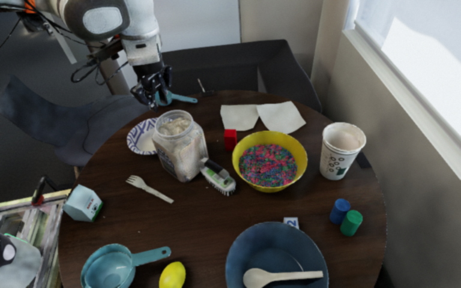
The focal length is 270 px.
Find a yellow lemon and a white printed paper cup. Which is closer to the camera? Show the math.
Yellow lemon: at (169, 275), depth ≈ 48.0 cm
White printed paper cup: at (338, 149), depth ≈ 55.1 cm
Depths: 48.0 < 55.1
Closer to the camera: yellow lemon
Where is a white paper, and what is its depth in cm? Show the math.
Pixel: (279, 113)
Edge pixels: (261, 120), (301, 116)
Apparent size = √((301 − 261)² + (120 − 116)²) = 40 px
Real size ≈ 12.1 cm
Depth = focal length × real size ÷ apparent size = 270 × 12.1 ÷ 40 = 81.7 cm
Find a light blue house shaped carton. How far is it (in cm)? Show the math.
Pixel: (89, 205)
Edge pixels: (69, 196), (97, 214)
Apparent size = √((97 − 69)² + (214 − 196)²) = 33 px
Real size ≈ 8.0 cm
Depth = focal length × real size ÷ apparent size = 270 × 8.0 ÷ 33 = 65.5 cm
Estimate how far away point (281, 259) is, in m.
0.52
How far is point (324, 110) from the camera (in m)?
2.01
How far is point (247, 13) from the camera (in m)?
1.84
